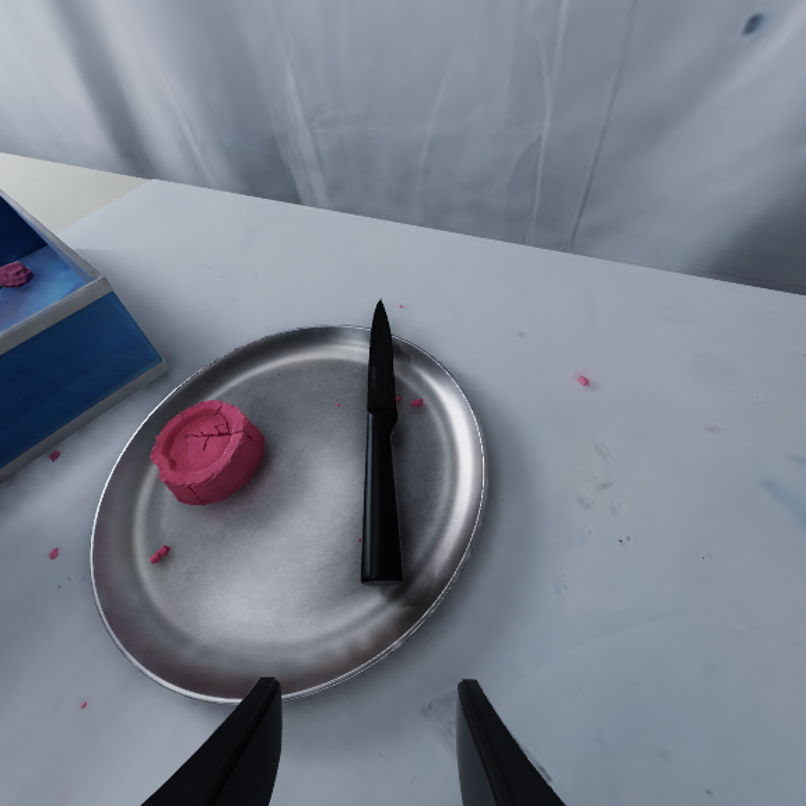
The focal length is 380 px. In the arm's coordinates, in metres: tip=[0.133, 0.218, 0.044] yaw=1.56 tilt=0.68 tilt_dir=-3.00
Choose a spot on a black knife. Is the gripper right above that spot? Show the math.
Black knife: pixel (385, 567)
Going straight down, the gripper lands at: (403, 701)
Error right in the image ≈ -0.006 m
Error up in the image ≈ 0.056 m
Image right, in the arm's axes = (cos(yaw), sin(yaw)) = (cos(1.56), sin(1.56)) = (0.011, 1.000)
Image up, in the arm's axes = (-sin(yaw), cos(yaw)) = (-1.000, 0.011)
Move = error right · image right + error up · image up = -0.006 · (0.011, 1.000) + 0.056 · (-1.000, 0.011) = (-0.056, -0.005) m
Goal = tip + move = (0.133, 0.218) + (-0.056, -0.005) = (0.077, 0.213) m
Length of the move = √((-0.056)² + (-0.005)²) = 0.056 m
Lined up (within 0.02 m)? 0.056 ≥ 0.02, so no
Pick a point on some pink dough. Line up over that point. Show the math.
Pink dough: pixel (171, 441)
Going straight down, the gripper lands at: (403, 701)
Error right in the image ≈ -0.157 m
Error up in the image ≈ 0.143 m
Image right, in the arm's axes = (cos(yaw), sin(yaw)) = (cos(1.56), sin(1.56)) = (0.011, 1.000)
Image up, in the arm's axes = (-sin(yaw), cos(yaw)) = (-1.000, 0.011)
Move = error right · image right + error up · image up = -0.157 · (0.011, 1.000) + 0.143 · (-1.000, 0.011) = (-0.145, -0.155) m
Goal = tip + move = (0.133, 0.218) + (-0.145, -0.155) = (-0.012, 0.063) m
Length of the move = √((-0.145)² + (-0.155)²) = 0.212 m
Already lined up (within 0.02 m)? 0.212 ≥ 0.02, so no
